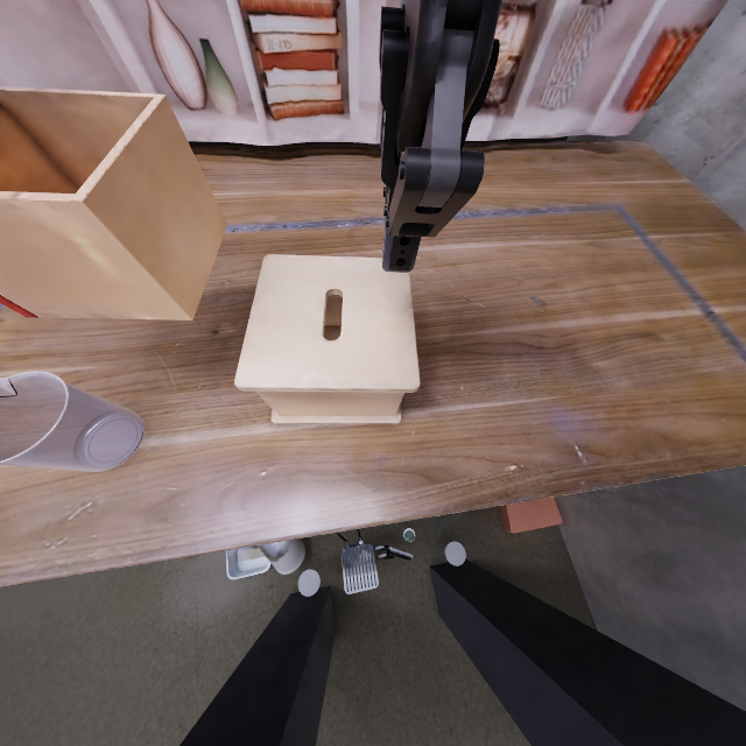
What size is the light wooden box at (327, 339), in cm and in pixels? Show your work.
True size ≈ 14.9 cm
Opposite edges: (244, 339), (416, 339)
Size in pixels = 416 − 244 = 172 px
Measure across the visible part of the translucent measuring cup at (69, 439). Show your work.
True size ≈ 7.6 cm
Opposite edges: (67, 469), (73, 386)
Size in pixels = √((73 − 67)² + (469 − 386)²) = 83 px
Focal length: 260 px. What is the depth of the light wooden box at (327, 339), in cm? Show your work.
Distance from the camera = focal length × true size / size in pixels = 260 × 14.9 / 172 = 22.5 cm
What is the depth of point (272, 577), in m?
0.937
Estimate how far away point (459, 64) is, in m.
0.077
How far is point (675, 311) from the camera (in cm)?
41.4
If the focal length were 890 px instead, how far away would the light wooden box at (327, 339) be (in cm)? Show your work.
Distance from the camera = focal length × true size / size in pixels = 890 × 14.9 / 172 = 77.1 cm
